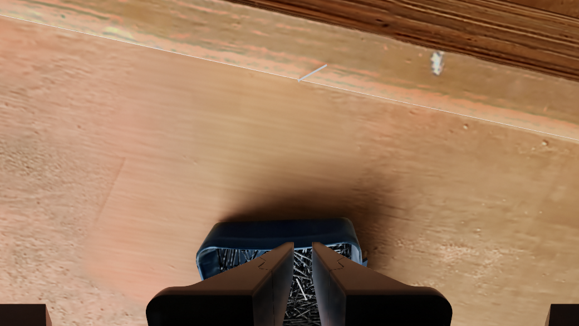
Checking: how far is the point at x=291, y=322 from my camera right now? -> 20.8 cm
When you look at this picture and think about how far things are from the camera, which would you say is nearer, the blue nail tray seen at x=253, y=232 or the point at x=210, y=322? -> the point at x=210, y=322
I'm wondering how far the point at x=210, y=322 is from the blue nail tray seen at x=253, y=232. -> 10.7 cm
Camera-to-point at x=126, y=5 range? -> 16.3 cm
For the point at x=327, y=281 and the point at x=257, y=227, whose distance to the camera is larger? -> the point at x=257, y=227
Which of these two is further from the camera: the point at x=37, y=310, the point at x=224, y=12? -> the point at x=224, y=12
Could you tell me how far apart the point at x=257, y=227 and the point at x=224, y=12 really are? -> 13.7 cm
